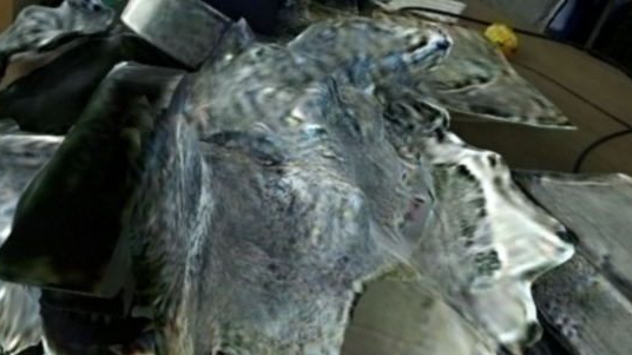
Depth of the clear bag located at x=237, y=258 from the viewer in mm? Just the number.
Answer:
248
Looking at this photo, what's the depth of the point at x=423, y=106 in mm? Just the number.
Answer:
449
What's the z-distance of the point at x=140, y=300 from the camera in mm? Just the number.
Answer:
112
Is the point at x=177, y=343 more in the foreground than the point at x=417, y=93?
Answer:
yep
